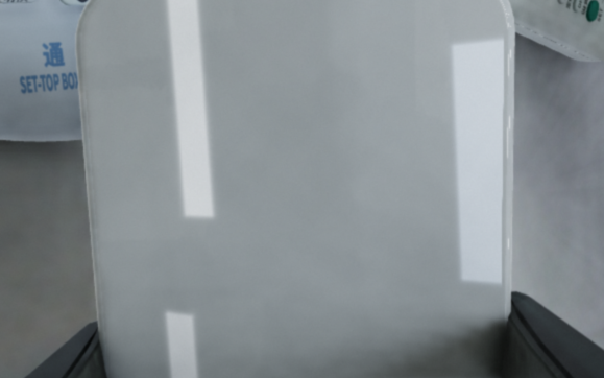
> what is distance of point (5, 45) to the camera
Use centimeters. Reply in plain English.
Point (5, 45) lies at roughly 14.0 centimeters from the camera.
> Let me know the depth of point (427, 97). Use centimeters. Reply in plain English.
The range from the camera to point (427, 97) is 8.6 centimeters.
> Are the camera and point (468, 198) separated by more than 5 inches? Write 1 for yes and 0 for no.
0
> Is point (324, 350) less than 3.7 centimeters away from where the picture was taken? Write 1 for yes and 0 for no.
0
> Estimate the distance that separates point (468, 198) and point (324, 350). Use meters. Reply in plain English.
As the crow flies, point (468, 198) to point (324, 350) is 0.027 meters.
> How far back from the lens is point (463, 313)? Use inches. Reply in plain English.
From the lens, point (463, 313) is about 3.6 inches away.
